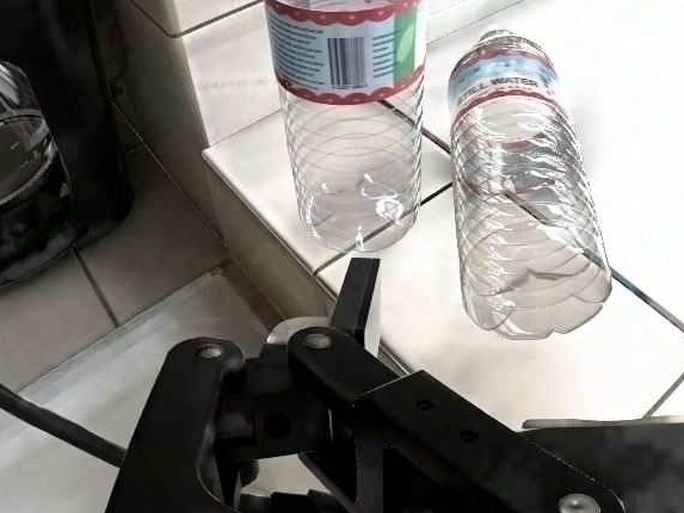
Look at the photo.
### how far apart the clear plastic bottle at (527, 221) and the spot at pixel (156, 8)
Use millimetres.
around 217mm

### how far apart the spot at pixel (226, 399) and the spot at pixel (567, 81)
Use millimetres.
around 359mm

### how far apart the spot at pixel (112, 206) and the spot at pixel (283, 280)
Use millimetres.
around 169mm

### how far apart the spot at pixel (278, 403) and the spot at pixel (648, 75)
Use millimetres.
around 389mm

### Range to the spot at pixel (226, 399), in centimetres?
around 10.6cm

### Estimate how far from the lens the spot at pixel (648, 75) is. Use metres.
around 0.391m

